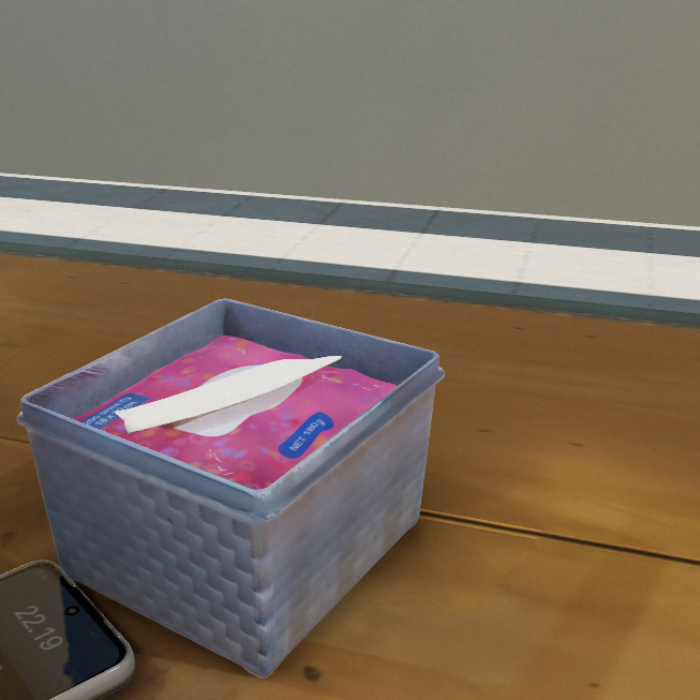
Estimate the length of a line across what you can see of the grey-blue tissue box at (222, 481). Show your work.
True span ≈ 17.0 cm
Endpoints: (27, 432), (408, 529)
Span in the image = √((408 − 27)² + (529 − 432)²) = 393 px
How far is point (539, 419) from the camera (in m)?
0.510
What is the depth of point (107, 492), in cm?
34.4
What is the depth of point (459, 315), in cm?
64.5
